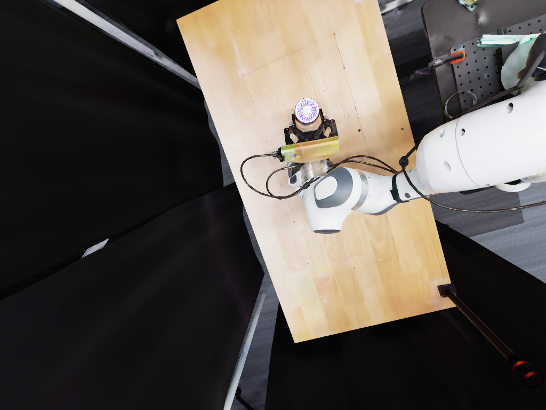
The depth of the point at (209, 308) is 42.5 inches.
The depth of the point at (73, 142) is 26.8 inches.
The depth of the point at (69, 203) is 24.8 inches.
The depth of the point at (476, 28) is 32.6 inches.
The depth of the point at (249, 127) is 36.9 inches.
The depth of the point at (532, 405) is 25.3 inches.
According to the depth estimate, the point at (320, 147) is 25.4 inches from the camera.
